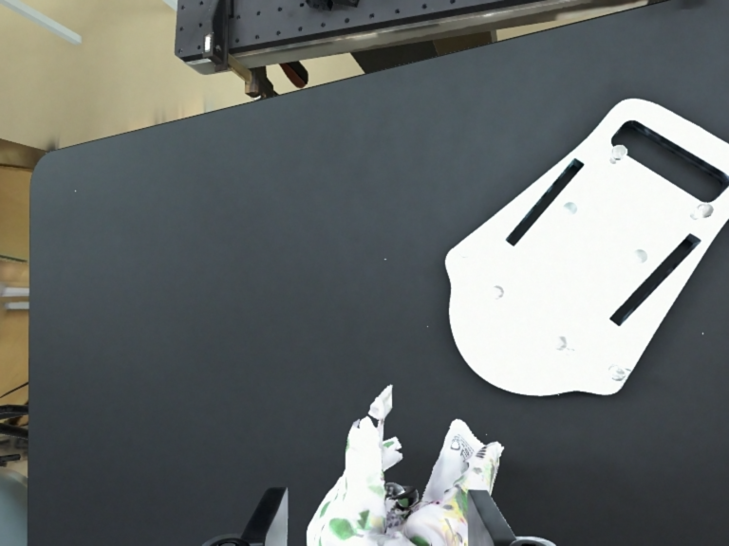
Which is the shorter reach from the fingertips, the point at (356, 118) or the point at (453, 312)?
Closer one's the point at (453, 312).

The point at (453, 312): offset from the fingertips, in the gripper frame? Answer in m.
Go 0.082 m right, 0.063 m up and 0.270 m forward.

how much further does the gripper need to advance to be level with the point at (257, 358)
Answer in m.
It's 0.371 m.

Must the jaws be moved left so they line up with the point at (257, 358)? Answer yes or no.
yes

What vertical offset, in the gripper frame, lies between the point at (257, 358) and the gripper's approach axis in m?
Looks like 0.005 m up.

